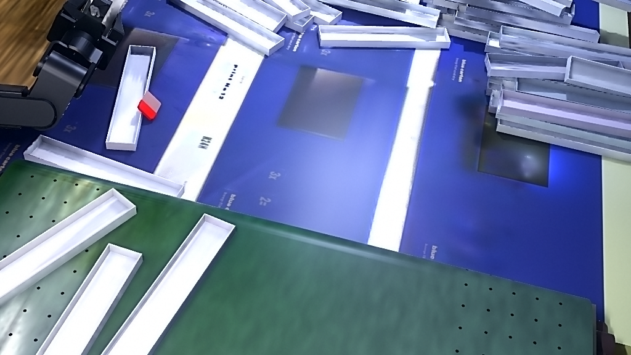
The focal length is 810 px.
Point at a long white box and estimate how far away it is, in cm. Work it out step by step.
Pixel: (114, 206)
Edge pixels: (49, 228), (70, 259)
Size in the image = sqrt((70 - 49)**2 + (259 - 228)**2) = 37 px
Real size ~ 5.9 cm
Distance = focal length * real size / size in the image = 810 * 5.9 / 37 = 129.2 cm
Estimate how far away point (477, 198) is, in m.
1.535
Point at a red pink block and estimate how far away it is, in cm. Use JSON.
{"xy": [146, 107], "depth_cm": 158.7}
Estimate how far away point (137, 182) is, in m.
1.479
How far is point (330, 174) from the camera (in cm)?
154.3
